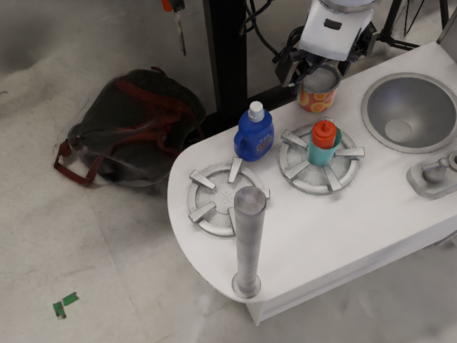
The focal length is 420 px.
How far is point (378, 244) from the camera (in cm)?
65.4
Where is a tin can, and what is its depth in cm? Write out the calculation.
Location: (315, 104)
Opposite edges: (297, 95), (332, 101)
Apparent size = sqrt((332 - 297)^2 + (101 - 95)^2) = 36 px
True size: about 6.1 cm
Depth = focal length * true size / apparent size = 420 * 6.1 / 36 = 71.2 cm
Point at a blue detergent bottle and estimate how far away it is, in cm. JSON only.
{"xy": [246, 148], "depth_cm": 69.6}
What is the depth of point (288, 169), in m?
0.692
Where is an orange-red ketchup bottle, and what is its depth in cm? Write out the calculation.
Location: (323, 131)
Opposite edges: (312, 131), (335, 136)
Apparent size = sqrt((335 - 312)^2 + (136 - 131)^2) = 24 px
True size: about 3.4 cm
Depth = focal length * true size / apparent size = 420 * 3.4 / 24 = 59.5 cm
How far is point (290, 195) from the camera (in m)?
0.702
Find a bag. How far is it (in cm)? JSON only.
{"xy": [117, 138], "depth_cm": 109.7}
